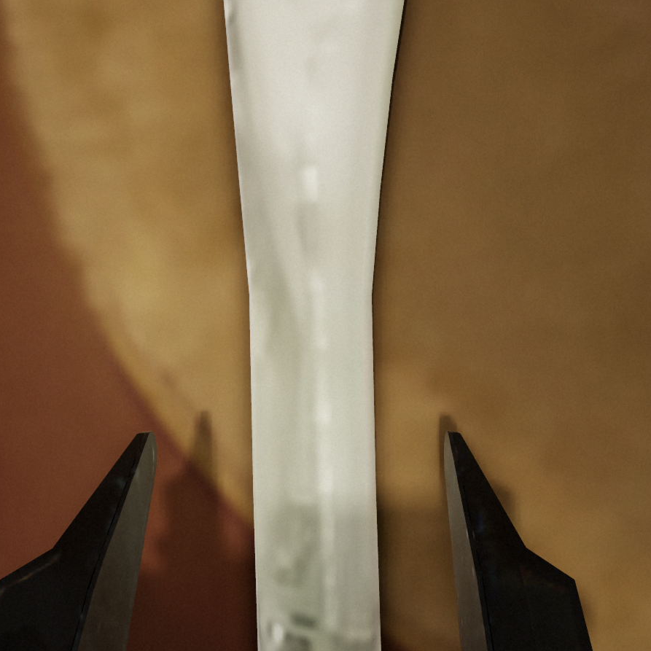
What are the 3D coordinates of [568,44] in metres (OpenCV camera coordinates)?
(0.043, -0.050, 0.154)

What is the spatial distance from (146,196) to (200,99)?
0.87 inches

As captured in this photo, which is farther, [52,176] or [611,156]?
[52,176]

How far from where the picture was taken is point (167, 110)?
0.170 metres

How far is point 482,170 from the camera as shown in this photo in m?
0.161

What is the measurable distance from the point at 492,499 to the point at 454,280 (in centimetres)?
5.6

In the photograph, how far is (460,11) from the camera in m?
0.157

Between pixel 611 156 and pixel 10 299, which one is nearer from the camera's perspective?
pixel 611 156

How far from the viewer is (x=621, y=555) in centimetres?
16.7

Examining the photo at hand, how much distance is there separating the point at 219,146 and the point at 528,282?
0.065 m

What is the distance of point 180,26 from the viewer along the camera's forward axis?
16.7cm

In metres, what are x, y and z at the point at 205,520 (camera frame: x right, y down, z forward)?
(-0.025, 0.041, 0.183)

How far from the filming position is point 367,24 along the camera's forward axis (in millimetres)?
147

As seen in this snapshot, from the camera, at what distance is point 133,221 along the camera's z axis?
175mm

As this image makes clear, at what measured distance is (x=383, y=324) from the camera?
169 mm

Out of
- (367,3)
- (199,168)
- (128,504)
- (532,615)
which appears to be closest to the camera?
(532,615)

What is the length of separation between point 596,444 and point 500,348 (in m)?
0.026
